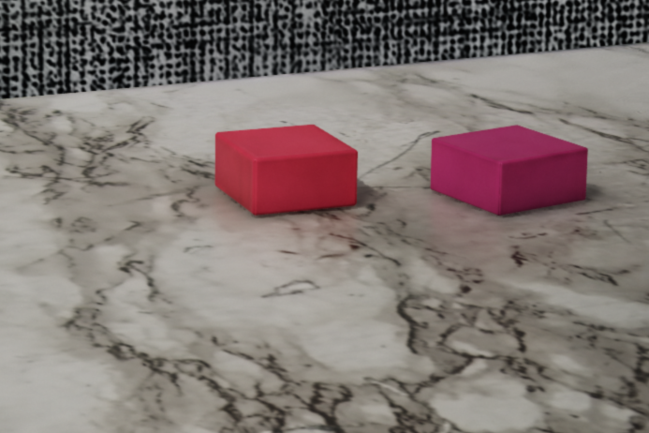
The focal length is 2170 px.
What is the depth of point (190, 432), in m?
0.419
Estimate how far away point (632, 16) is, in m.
0.870
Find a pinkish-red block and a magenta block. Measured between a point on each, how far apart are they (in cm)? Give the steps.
Pinkish-red block: at (298, 169), depth ≈ 56.3 cm
Magenta block: at (527, 180), depth ≈ 56.5 cm
Offset in the image plane ≈ 6.0 cm
Depth offset = 56.5 - 56.3 = 0.2 cm
Straight-line distance = √(offset in the image plane² + depth offset²) = √(6.0² + 0.2²) = 6.0 cm
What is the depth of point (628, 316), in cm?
48.7
